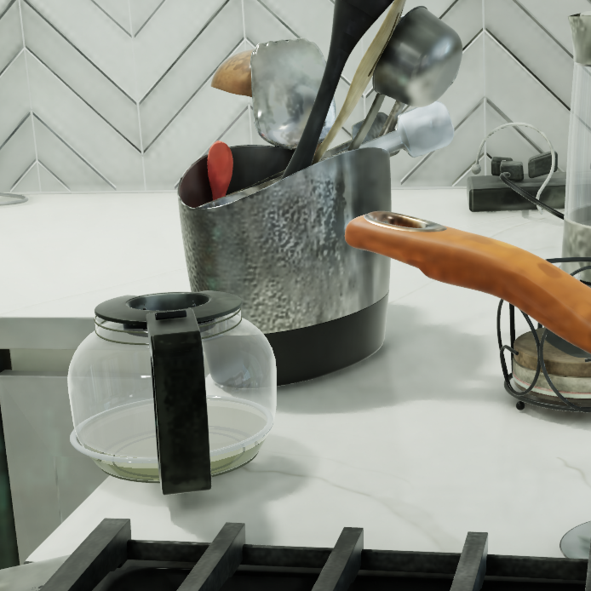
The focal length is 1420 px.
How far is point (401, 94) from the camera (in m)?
0.972
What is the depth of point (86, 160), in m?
1.890
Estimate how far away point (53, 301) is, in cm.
132.2
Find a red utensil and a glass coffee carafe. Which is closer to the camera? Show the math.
Red utensil: at (216, 176), depth ≈ 105.5 cm
Glass coffee carafe: at (169, 358), depth ≈ 77.1 cm
Depths: 77.1 < 105.5
Closer: glass coffee carafe
